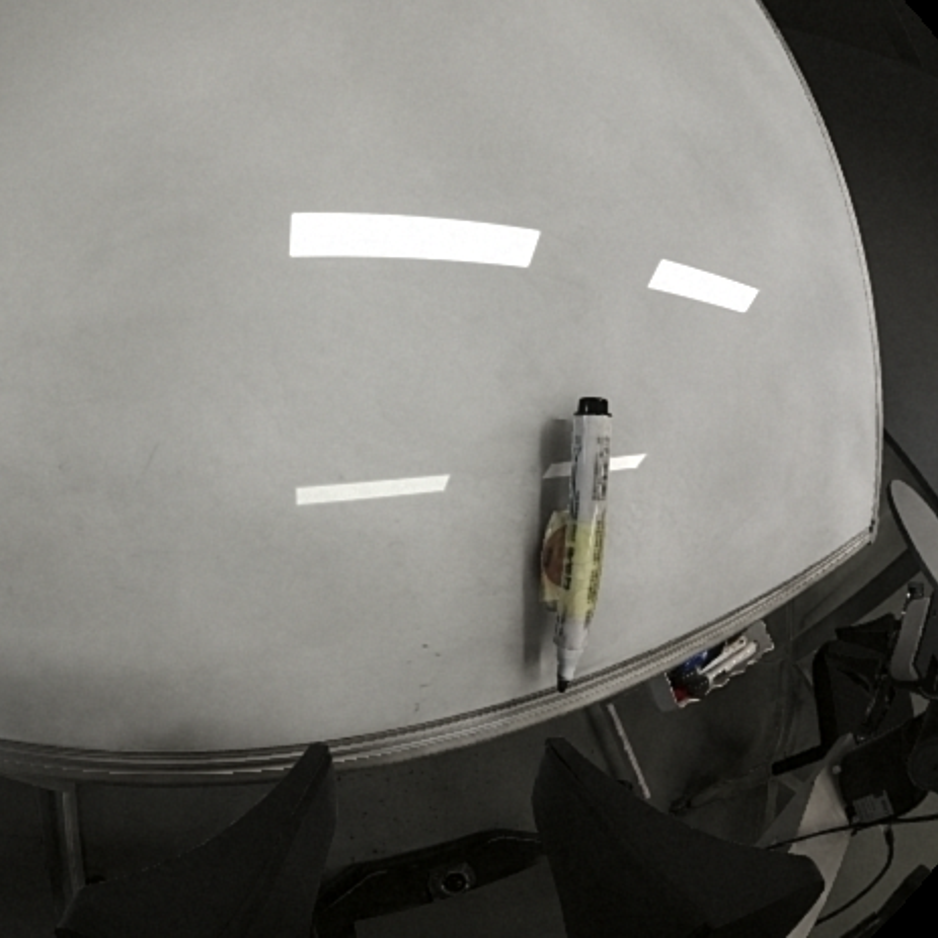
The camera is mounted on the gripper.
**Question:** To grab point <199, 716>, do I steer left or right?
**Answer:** Left.

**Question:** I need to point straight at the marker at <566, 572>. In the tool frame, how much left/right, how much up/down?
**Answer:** Right: 5.7 cm and up: 2.3 cm.

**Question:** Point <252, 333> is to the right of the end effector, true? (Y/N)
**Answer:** N.

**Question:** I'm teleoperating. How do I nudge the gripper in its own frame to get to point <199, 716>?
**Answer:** Left: 9.4 cm, down: 3.6 cm and forward: 6.2 cm.

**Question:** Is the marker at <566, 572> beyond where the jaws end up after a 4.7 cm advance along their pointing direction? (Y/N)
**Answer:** Y.

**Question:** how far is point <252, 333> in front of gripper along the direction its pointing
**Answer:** About 7.0 cm.

